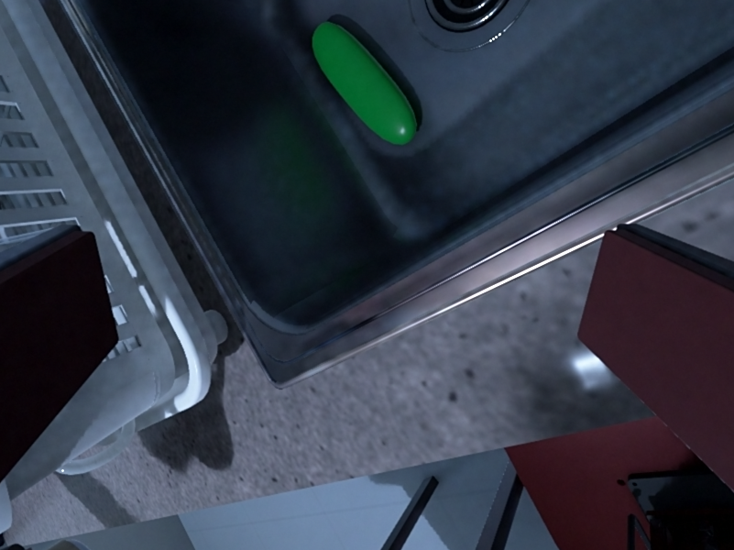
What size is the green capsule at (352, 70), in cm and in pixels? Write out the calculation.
Actual size ≈ 14.9 cm
Endpoints: (317, 27), (410, 140)
Apparent size = √((410 - 317)² + (140 - 27)²) = 146 px
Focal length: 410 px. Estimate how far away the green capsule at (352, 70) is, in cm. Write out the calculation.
Distance = focal length × actual size / apparent size = 410 × 14.9 / 146 = 41.8 cm
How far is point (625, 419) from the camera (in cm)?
16.6
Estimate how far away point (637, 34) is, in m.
0.29
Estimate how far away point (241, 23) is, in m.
0.44
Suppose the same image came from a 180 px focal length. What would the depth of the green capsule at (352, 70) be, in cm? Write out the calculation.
Distance = focal length × actual size / apparent size = 180 × 14.9 / 146 = 18.4 cm
